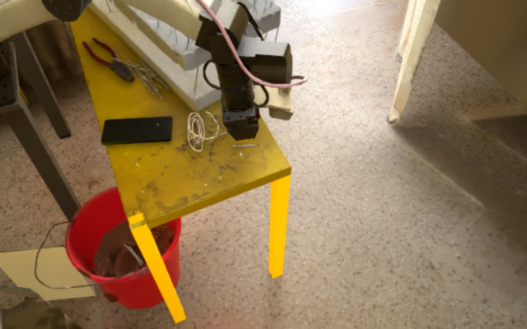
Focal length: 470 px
Q1. Depth comparison between the black phone located at 132,133 and the red bucket located at 86,233: which is farther? Answer in JSON.
A1. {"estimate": "red bucket"}

Q2. Find the depth of the red handled pliers located at 122,67. (in cm) No need to be exact. Answer in JSON.
A2. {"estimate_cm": 110}

Q3. Compute the real length of the black phone located at 132,133. (in cm) No need to be exact. Answer in JSON.
A3. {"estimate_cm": 15}

